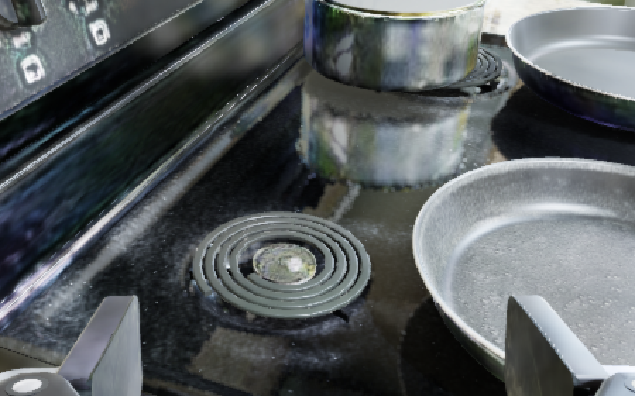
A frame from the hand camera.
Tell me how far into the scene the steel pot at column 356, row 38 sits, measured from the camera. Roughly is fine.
around 32 in

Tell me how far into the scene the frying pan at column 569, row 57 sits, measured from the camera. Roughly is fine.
around 37 in

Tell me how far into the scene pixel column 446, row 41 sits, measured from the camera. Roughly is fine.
around 32 in

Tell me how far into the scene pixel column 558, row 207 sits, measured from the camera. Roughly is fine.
around 25 in

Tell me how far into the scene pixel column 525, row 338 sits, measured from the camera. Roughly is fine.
around 6 in

